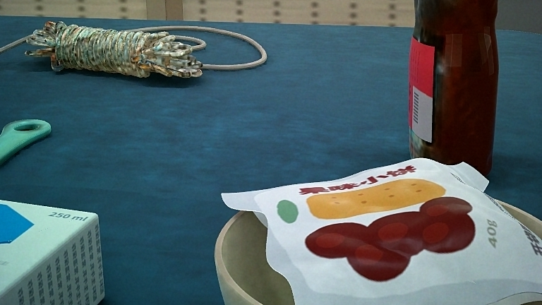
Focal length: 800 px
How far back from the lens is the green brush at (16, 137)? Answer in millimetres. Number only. 523
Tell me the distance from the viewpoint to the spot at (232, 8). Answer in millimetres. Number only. 1181
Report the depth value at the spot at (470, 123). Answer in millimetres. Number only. 447
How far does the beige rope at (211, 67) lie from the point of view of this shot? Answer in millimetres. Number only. 707
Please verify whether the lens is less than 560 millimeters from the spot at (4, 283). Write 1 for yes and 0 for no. 1
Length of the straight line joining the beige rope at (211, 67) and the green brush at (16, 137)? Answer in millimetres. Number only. 225
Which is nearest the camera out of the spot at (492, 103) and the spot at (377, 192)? spot at (377, 192)
